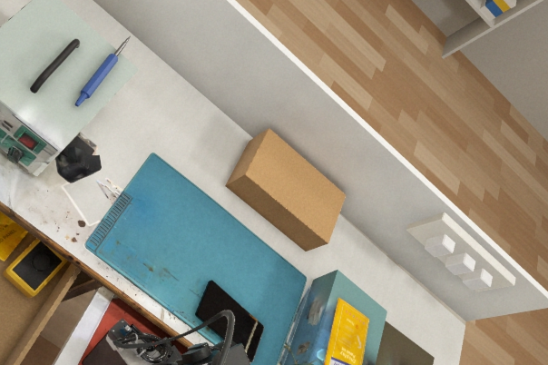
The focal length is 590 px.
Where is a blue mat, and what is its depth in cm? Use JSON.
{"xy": [173, 269], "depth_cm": 111.2}
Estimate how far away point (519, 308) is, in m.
1.407
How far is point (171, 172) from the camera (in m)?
1.181
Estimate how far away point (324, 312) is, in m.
1.170
